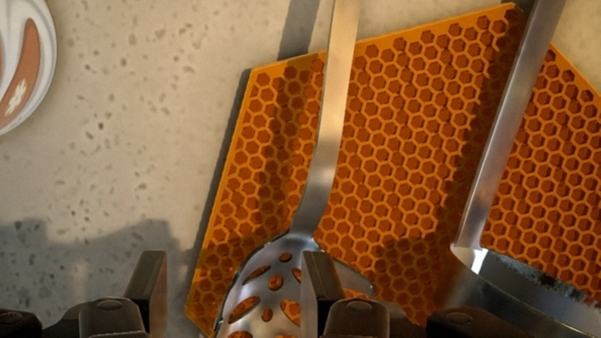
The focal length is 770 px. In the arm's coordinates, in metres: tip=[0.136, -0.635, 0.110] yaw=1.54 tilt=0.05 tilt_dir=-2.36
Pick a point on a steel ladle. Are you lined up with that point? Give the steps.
Steel ladle: at (509, 277)
Going straight down, the gripper lands at: (242, 205)
Error right in the picture: about 0.100 m
Error up in the picture: about -0.026 m
Picture right, in the arm's axes = (cos(yaw), sin(yaw)) = (cos(1.54), sin(1.54)) = (0.031, 1.000)
Picture up, in the arm's axes = (-sin(yaw), cos(yaw)) = (-1.000, 0.031)
Move = error right * picture right + error up * picture up = 0.100 * (0.031, 1.000) + (-0.026) * (-1.000, 0.031) = (0.029, 0.099) m
New position = tip + move = (0.136, -0.635) + (0.029, 0.099) = (0.165, -0.536) m
Length of the move = sqrt(0.029^2 + 0.099^2) = 0.103 m
Lined up (within 0.02 m)? 0.103 >= 0.02, so no
